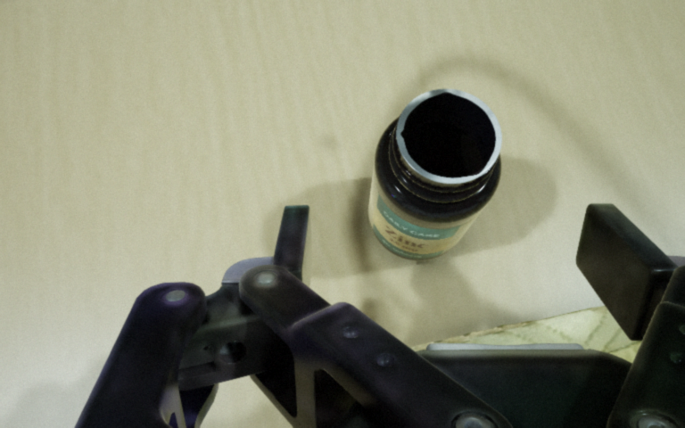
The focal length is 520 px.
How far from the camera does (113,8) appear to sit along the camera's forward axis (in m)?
0.296

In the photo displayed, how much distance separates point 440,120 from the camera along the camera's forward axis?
0.196 m

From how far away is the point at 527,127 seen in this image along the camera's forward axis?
27.1 centimetres

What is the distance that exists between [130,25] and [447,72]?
0.177m

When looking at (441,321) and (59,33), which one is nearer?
(441,321)

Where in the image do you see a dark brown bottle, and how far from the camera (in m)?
(417,209), 0.185 m

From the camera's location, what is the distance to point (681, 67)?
28.1 centimetres

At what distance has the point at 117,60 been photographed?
28.5cm

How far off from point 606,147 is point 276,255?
209 millimetres

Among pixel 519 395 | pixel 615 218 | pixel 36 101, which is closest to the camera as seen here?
pixel 519 395

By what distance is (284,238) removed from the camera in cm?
13.6

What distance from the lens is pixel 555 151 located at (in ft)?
0.874

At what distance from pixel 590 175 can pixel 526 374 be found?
7.85 inches

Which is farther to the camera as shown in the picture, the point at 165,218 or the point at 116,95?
the point at 116,95

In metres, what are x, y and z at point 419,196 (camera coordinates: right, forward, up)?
(0.027, 0.182, 0.006)

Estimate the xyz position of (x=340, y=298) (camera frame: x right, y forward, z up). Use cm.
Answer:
(-0.1, 24.4, -3.9)

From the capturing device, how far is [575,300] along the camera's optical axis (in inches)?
9.54

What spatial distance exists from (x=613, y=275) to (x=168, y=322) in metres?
0.113
